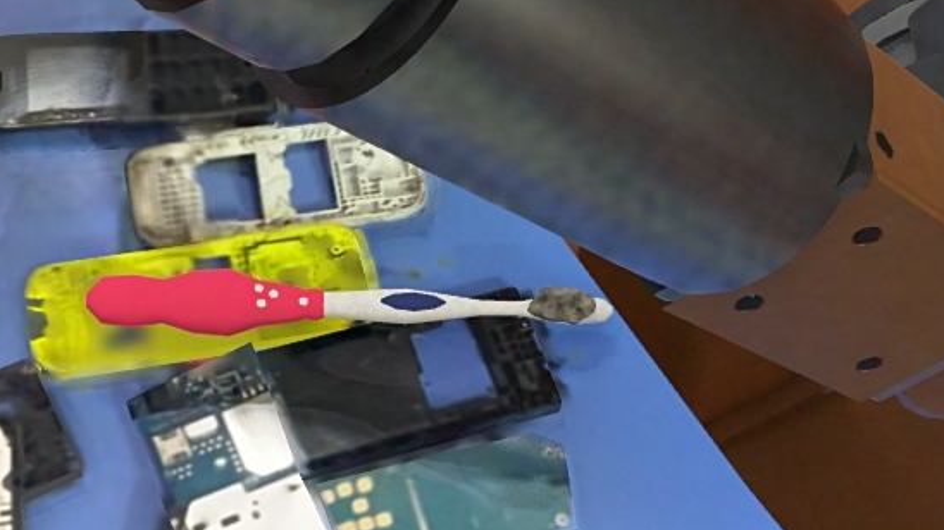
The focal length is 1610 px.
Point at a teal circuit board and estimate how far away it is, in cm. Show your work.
Pixel: (514, 472)
Edges: (330, 527), (569, 479)
Apparent span = sqrt((569 - 330)**2 + (527 - 479)**2) = 244 px
Physical span ~ 8.2 cm
Distance = focal length * physical span / apparent span = 1610 * 8.2 / 244 = 54.1 cm
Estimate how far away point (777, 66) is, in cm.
24.4
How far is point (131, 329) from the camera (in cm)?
54.9
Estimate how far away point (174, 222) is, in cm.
56.8
